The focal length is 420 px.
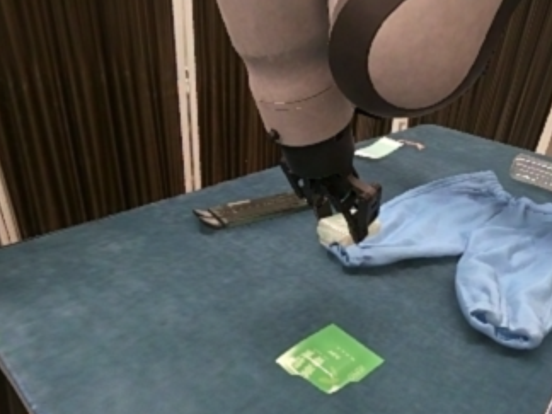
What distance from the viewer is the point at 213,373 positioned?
18.03 inches

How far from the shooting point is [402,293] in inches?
23.30

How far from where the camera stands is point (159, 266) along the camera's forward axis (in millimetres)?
637

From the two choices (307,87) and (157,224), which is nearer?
(307,87)

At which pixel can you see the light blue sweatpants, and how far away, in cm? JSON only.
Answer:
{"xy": [511, 268], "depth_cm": 63.0}

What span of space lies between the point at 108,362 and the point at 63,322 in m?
0.09

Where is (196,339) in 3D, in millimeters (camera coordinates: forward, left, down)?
(504, 92, 158)

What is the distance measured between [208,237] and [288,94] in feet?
1.34

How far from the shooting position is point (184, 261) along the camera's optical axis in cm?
65.1

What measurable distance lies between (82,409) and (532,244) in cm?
70.6

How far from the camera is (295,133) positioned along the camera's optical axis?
1.252 feet

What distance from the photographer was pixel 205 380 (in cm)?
45.0

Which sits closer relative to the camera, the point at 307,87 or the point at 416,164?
the point at 307,87

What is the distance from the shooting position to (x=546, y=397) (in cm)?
42.9

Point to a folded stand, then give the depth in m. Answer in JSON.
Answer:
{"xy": [246, 215], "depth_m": 0.758}

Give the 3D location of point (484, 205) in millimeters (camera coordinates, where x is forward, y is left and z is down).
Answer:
(795, -413, -3)

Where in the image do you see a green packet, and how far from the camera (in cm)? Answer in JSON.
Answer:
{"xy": [324, 360], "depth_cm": 46.7}

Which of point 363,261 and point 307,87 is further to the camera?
point 363,261

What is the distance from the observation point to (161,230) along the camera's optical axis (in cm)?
73.0

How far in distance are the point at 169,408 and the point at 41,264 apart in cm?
33.0
